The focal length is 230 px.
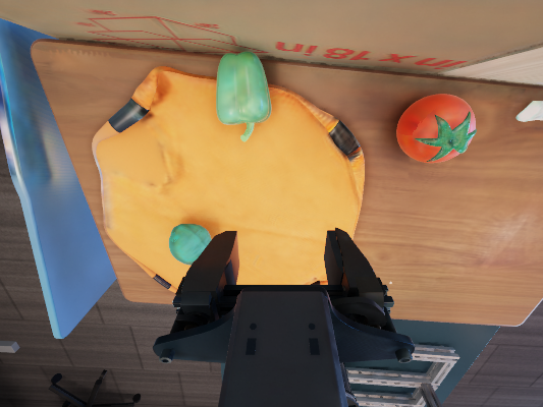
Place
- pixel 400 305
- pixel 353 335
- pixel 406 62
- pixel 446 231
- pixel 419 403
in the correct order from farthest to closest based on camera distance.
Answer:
pixel 419 403, pixel 400 305, pixel 446 231, pixel 406 62, pixel 353 335

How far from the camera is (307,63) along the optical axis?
21.8 cm

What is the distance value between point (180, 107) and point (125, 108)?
5.1 centimetres

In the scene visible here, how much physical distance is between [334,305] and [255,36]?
0.18 meters

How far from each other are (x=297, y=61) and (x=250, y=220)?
179mm

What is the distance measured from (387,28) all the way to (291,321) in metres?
0.16

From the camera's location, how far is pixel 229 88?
7.46 inches

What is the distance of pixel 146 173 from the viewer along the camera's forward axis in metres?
0.27

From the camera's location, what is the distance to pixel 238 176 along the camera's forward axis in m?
0.27

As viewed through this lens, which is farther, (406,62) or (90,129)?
(90,129)

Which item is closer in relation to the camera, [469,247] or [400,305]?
[469,247]

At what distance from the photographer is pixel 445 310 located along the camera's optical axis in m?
0.35

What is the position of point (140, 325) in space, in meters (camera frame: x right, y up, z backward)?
(-0.851, -0.790, -1.545)

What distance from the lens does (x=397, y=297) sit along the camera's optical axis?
1.129 ft

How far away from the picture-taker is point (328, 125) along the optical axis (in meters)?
0.23

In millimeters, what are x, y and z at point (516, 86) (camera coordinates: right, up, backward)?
(237, 113, -217)

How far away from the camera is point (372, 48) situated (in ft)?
0.55
